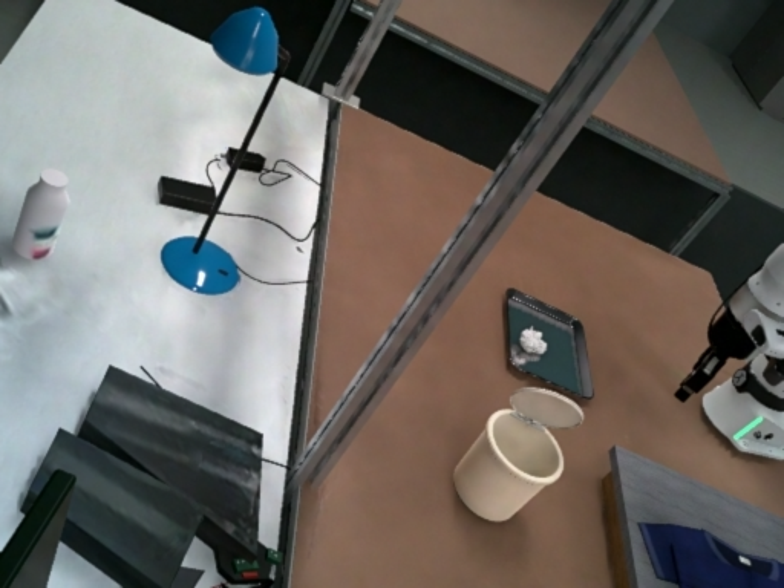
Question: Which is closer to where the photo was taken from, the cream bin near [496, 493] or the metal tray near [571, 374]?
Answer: The cream bin

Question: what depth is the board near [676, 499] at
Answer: 1.65 m

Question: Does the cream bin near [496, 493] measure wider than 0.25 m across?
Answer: No

